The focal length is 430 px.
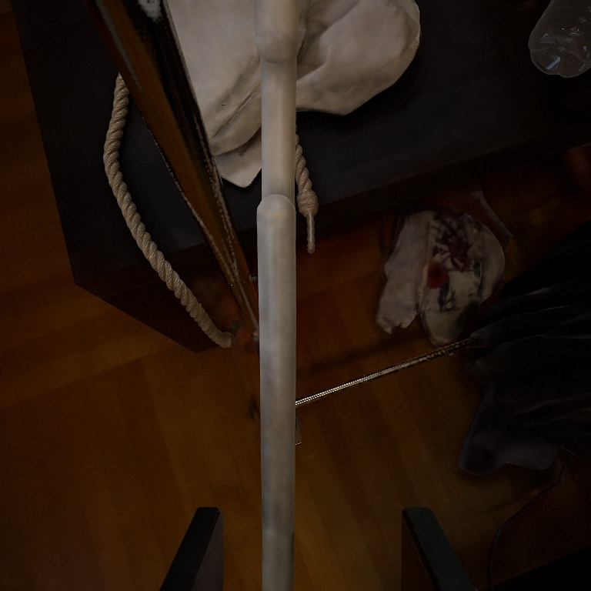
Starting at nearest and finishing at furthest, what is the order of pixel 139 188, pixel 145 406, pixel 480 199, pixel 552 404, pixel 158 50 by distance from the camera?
pixel 158 50
pixel 139 188
pixel 552 404
pixel 145 406
pixel 480 199

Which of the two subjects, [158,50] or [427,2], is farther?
[427,2]

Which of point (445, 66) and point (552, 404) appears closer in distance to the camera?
point (445, 66)

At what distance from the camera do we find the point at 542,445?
0.68 metres

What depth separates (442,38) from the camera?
16.06 inches

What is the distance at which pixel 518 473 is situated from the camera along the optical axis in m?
0.73

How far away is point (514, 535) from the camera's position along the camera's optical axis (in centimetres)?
70.8

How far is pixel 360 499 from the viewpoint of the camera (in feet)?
2.36

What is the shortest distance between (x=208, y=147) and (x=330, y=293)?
0.61 m

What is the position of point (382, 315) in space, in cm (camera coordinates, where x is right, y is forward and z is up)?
(15.6, 76.2, -3.6)

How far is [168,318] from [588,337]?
0.49 meters

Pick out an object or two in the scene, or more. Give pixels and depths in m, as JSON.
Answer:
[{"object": "crumpled patterned cloth", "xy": [432, 268], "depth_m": 0.773}, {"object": "rope", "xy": [188, 295], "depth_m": 0.346}, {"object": "white clothes hanger", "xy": [279, 131], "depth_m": 0.082}, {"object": "clothes rack", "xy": [176, 120], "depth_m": 0.178}]

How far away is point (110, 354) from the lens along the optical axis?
77.9 cm

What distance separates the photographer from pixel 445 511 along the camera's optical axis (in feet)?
2.35

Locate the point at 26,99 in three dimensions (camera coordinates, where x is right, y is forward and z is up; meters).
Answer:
(-0.578, 0.916, 0.421)

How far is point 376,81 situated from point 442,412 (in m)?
0.59

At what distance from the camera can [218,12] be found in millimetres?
336

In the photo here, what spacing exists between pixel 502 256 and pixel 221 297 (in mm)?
520
